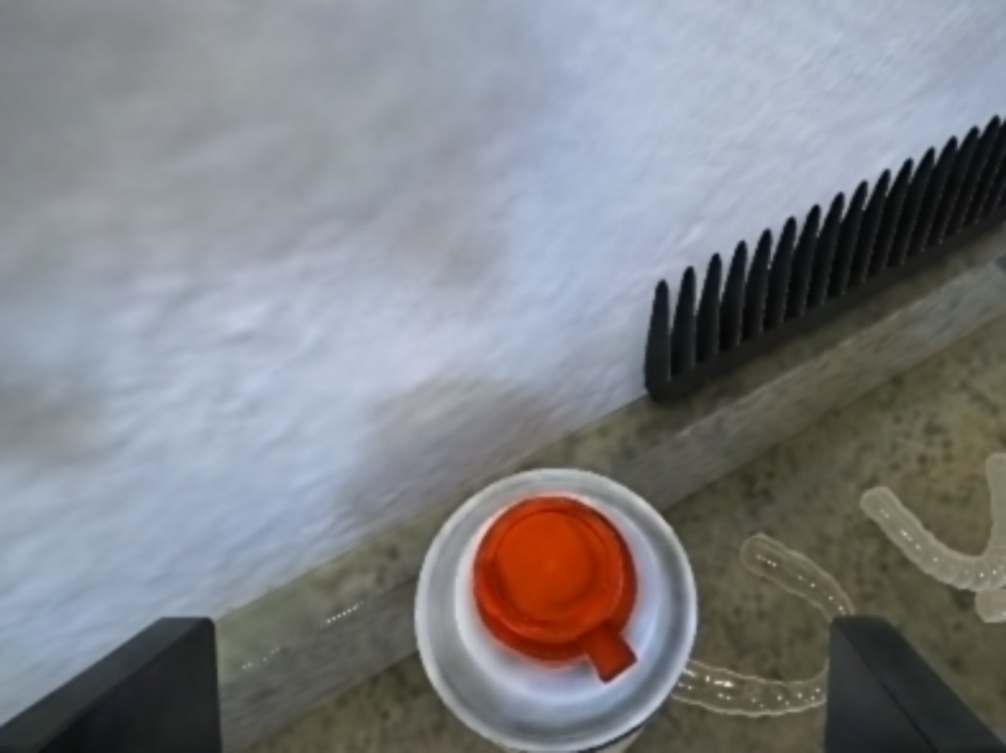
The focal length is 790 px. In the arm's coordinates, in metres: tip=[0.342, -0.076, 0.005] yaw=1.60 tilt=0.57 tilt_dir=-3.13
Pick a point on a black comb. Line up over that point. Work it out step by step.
Black comb: pixel (876, 244)
Going straight down, the gripper lands at: (542, 681)
Gap right in the picture: about 0.099 m
Gap up in the picture: about 0.132 m
Picture right, in the arm's axes = (cos(yaw), sin(yaw)) = (cos(1.60), sin(1.60)) = (-0.029, 1.000)
Picture up, in the arm's axes = (-sin(yaw), cos(yaw)) = (-1.000, -0.029)
Move = gap right * picture right + gap up * picture up = 0.099 * (-0.029, 1.000) + 0.132 * (-1.000, -0.029) = (-0.135, 0.095) m
Target = tip + move = (0.342, -0.076) + (-0.135, 0.095) = (0.207, 0.019) m
Length of the move = sqrt((-0.135)^2 + 0.095^2) = 0.165 m
Already lined up (within 0.02 m)? 0.165 >= 0.02, so no
